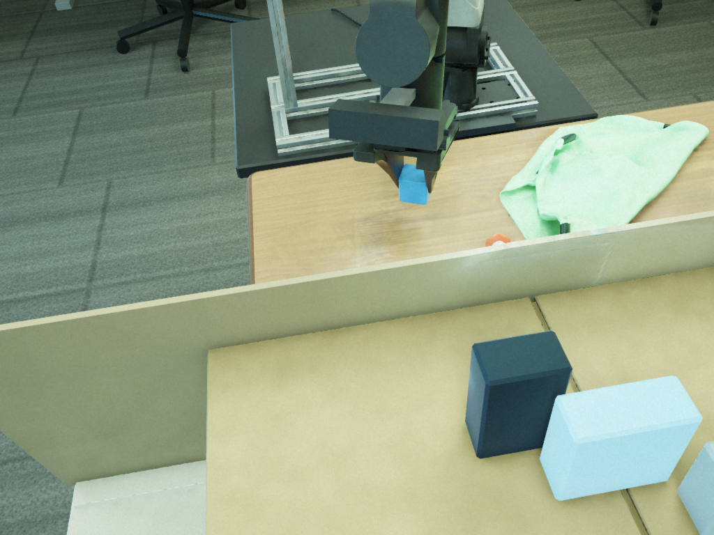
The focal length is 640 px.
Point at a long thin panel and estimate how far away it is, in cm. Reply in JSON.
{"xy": [98, 389], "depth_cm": 50.0}
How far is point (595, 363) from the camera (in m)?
0.45
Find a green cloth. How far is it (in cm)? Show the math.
Position in the image: (606, 199)
Edge pixels: (504, 188), (686, 159)
Size in the image = √((686 - 504)² + (188 - 159)²) = 184 px
Real size ≈ 21.4 cm
Distance = focal length × real size / size in the image = 640 × 21.4 / 184 = 74.4 cm
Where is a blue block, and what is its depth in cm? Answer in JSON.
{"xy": [408, 191], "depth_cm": 67.7}
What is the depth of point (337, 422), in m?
0.43
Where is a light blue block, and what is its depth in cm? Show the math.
Position in the image: (648, 440)
Edge pixels: (541, 451), (700, 421)
Size in the image = √((700 - 541)² + (451 - 421)²) = 162 px
Real size ≈ 8.9 cm
Distance = focal length × real size / size in the image = 640 × 8.9 / 162 = 35.2 cm
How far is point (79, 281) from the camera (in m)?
1.78
